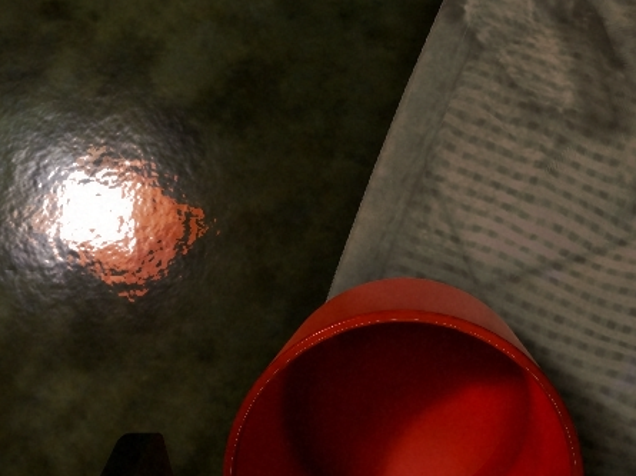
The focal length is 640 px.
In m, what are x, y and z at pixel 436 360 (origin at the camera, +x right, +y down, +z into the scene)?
(0.023, 0.024, 0.123)

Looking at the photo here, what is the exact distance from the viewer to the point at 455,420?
4.90 inches

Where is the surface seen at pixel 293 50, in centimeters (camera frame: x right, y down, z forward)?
(-0.6, -4.6, 16.0)

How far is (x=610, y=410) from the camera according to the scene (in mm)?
126

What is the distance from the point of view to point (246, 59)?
0.529 ft

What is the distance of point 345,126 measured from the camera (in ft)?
0.510

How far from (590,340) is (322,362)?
57 millimetres

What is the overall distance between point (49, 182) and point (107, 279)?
28 mm

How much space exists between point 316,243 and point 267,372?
0.202 feet

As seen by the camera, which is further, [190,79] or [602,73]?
[190,79]

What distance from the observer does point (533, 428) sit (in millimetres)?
114

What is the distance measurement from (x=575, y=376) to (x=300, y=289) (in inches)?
2.51

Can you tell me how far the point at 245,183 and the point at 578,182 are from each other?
0.252 feet

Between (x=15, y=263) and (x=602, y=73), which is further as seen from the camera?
(x=15, y=263)

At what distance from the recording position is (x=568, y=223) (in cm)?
13.4

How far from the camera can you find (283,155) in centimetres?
15.6

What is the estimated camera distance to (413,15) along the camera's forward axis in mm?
158

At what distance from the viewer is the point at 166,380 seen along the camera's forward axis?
5.92 inches

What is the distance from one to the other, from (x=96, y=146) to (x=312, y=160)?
0.169 ft

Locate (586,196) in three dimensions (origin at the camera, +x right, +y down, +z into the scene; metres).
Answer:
(0.059, -0.009, 0.134)
